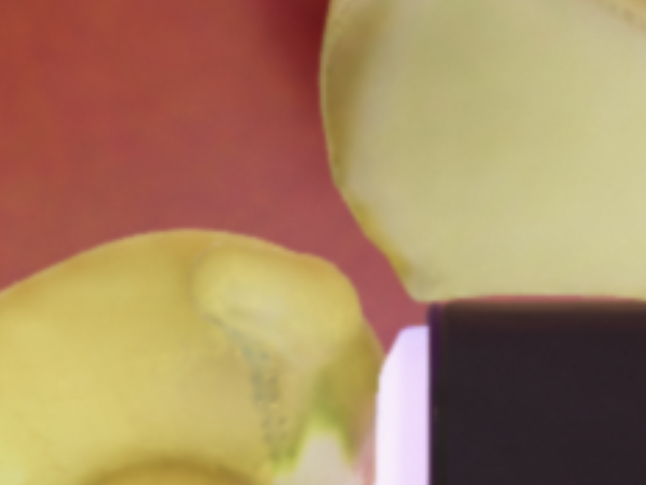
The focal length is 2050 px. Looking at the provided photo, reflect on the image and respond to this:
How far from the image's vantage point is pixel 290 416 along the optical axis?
127 mm

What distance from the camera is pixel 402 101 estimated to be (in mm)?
191

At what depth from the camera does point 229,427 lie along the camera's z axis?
0.412ft

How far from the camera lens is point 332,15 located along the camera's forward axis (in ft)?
0.612

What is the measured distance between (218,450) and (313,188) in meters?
0.106

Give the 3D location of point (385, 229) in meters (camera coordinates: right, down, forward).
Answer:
(0.006, -0.001, 0.204)

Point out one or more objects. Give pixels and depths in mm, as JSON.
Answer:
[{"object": "yellow wedge", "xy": [566, 9], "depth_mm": 184}]

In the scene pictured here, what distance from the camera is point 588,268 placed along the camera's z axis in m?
0.205

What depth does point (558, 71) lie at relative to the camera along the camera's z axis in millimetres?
189

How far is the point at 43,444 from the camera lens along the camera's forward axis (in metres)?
0.126

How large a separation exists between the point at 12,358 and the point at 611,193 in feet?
0.288

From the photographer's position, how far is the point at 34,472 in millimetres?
125

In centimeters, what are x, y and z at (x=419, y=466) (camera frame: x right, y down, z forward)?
(0.6, 1.3, 12.1)
